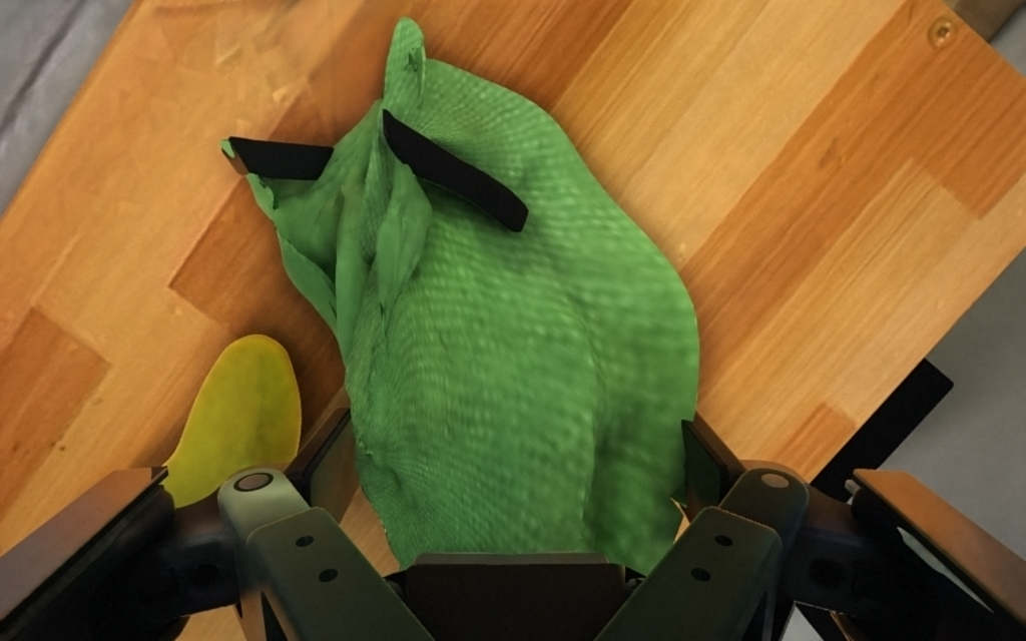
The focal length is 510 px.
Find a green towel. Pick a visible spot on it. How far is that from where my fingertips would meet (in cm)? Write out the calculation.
Where the fingertips would meet: at (512, 423), depth ≈ 15.5 cm
Green towel: at (483, 253), depth ≈ 12.8 cm
Ahead = object depth − fingertip depth = 12.8 − 15.5 = -2.7 cm
Right of the fingertips ≈ -0.7 cm
Down from the fingertips ≈ -4.8 cm
Distance = √(ahead² + right² + down²) = √((-2.7)² + (-0.7)² + (-4.8)²) = 5.6 cm
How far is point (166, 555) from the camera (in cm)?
8.8
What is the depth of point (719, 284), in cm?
15.3
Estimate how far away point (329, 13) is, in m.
0.142
